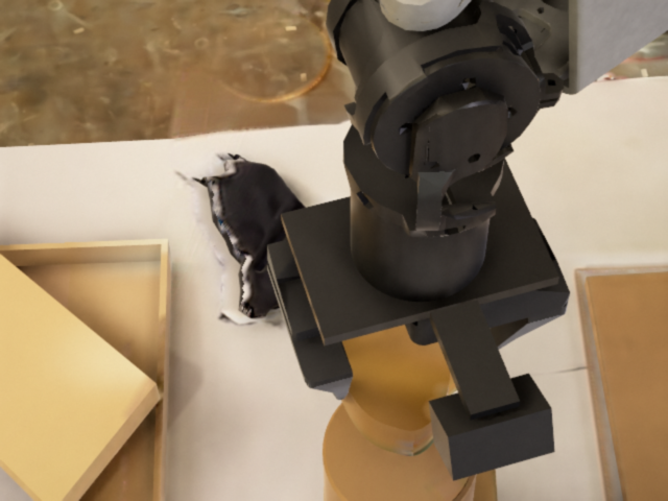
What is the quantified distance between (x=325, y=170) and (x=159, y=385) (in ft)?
0.647

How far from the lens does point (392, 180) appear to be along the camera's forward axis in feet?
1.897

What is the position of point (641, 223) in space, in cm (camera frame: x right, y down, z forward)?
(19.3, -1.7, 95.2)

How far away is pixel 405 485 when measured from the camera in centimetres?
73.7

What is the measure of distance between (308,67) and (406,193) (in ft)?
1.554

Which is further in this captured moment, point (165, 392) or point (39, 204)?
point (39, 204)

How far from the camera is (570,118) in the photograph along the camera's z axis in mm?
995

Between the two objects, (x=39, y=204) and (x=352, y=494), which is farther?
(x=39, y=204)

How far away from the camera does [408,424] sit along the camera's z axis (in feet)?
2.251

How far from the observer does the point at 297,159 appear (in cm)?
98.8

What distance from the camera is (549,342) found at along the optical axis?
2.964 ft

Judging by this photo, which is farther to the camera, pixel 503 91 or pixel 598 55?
pixel 598 55

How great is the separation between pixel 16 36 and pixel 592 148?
40.4 centimetres

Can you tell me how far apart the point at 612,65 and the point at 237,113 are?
0.470m

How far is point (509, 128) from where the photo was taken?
53.8 cm

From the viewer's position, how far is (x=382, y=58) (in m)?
0.513

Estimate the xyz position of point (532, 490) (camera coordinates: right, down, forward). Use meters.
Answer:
(0.111, 0.134, 0.848)

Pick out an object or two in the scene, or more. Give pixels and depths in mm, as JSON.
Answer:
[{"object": "heart shaped box", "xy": [370, 426], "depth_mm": 697}, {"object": "round brown container", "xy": [329, 484], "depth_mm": 745}]
